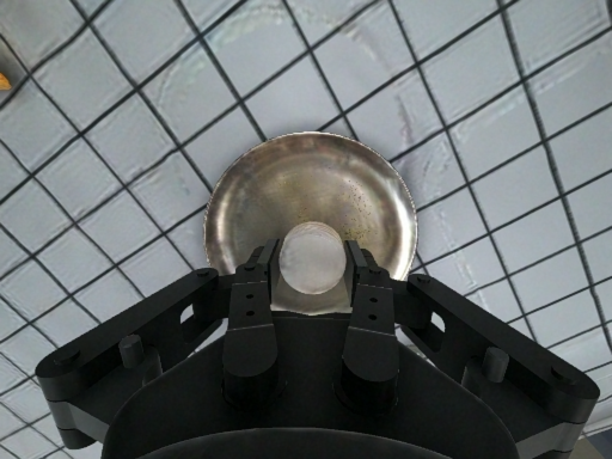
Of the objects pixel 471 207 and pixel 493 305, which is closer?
pixel 471 207

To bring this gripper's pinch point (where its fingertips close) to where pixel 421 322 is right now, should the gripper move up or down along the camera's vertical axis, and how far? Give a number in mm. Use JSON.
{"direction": "down", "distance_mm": 20}

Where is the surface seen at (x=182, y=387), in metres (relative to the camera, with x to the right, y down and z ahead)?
(-0.028, 0.036, 0.059)

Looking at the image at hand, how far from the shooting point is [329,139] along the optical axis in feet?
0.491

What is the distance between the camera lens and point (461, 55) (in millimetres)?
142

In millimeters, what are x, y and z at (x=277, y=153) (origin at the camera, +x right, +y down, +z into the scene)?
(-17, -46, 157)

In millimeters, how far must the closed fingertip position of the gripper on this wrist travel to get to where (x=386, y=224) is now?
57

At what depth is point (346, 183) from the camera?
0.164m

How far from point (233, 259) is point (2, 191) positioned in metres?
0.158

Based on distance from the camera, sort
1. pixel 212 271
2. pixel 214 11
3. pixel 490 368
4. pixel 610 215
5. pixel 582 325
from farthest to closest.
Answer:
1. pixel 582 325
2. pixel 610 215
3. pixel 214 11
4. pixel 212 271
5. pixel 490 368

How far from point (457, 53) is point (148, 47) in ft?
0.555

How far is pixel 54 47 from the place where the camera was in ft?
0.476

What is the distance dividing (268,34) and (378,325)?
0.507ft

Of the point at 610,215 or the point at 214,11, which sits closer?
the point at 214,11

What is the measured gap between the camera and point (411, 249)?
17.0 cm

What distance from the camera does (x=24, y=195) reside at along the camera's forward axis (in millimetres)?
174

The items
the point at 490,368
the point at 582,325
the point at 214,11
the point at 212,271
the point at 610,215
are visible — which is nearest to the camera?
the point at 490,368

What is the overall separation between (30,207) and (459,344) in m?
0.259

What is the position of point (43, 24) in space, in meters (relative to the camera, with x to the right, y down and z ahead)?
(-0.143, -0.112, 0.142)

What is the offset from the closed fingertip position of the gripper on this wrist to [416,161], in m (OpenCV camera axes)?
(0.064, -0.058, 0.007)

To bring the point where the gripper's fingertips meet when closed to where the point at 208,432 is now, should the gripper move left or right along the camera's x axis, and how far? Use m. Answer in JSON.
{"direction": "left", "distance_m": 0.022}

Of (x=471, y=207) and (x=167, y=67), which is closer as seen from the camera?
(x=167, y=67)

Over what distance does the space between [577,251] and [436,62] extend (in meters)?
0.158

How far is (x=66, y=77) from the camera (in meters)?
0.150

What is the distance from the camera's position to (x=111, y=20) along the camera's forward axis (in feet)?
0.460

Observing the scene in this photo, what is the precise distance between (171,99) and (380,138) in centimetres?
12.6

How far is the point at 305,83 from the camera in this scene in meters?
0.148
